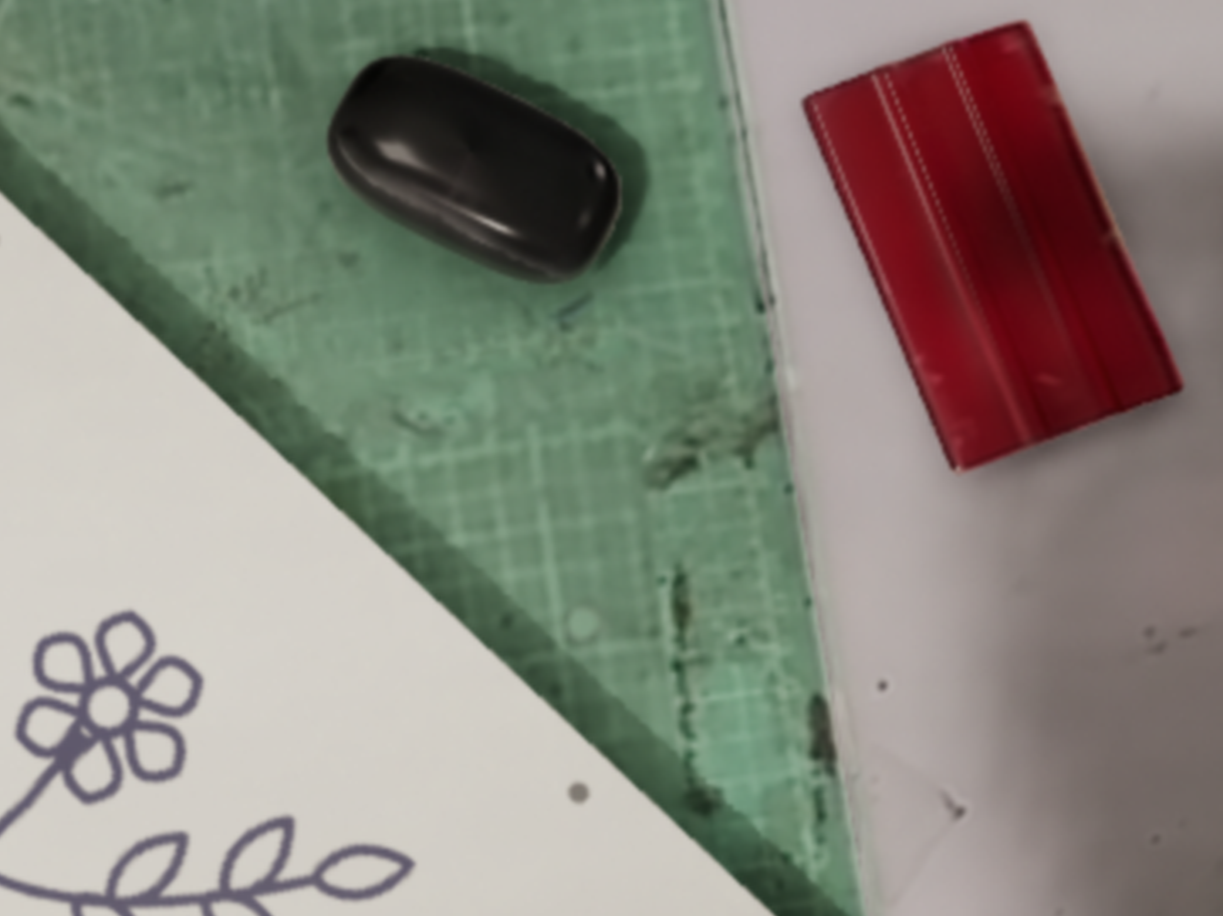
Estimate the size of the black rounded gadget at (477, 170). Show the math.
Real size ≈ 7.2 cm
Edges: (338, 101), (608, 236)
Size in pixels = sqrt((608 - 338)^2 + (236 - 101)^2) = 302 px
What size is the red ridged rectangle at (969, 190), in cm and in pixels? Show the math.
Real size ≈ 10.3 cm
Edges: (914, 54), (1069, 432)
Size in pixels = sqrt((1069 - 914)^2 + (432 - 54)^2) = 409 px
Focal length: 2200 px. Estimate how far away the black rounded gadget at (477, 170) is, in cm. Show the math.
Distance = focal length * real size / size in pixels = 2200 * 7.2 / 302 = 52.5 cm
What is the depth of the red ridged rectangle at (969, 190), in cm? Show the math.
Distance = focal length * real size / size in pixels = 2200 * 10.3 / 409 = 55.4 cm
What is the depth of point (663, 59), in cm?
55.3
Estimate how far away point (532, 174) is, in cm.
51.7
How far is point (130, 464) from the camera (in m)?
0.51
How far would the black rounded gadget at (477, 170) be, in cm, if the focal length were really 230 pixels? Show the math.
Distance = focal length * real size / size in pixels = 230 * 7.2 / 302 = 5.5 cm
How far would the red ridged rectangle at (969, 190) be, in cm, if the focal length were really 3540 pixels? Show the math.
Distance = focal length * real size / size in pixels = 3540 * 10.3 / 409 = 89.1 cm
